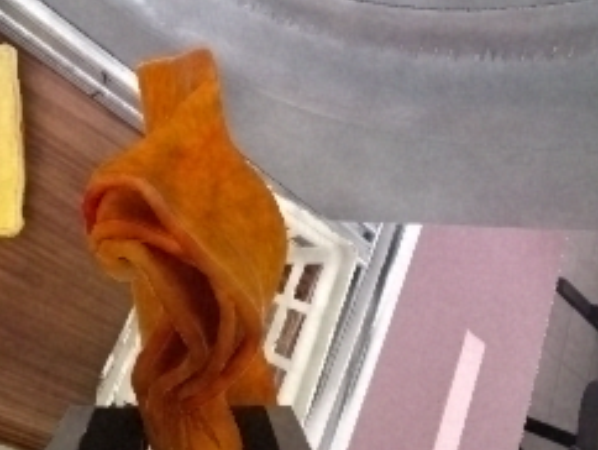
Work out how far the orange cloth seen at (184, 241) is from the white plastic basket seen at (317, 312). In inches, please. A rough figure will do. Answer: 8 inches
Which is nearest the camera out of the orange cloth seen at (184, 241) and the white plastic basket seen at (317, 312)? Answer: the orange cloth
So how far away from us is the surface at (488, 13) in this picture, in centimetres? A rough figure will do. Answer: 15 centimetres
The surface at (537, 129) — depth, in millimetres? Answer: 144 millimetres
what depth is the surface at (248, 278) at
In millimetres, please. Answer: 62 millimetres
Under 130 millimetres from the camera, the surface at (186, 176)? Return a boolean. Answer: true
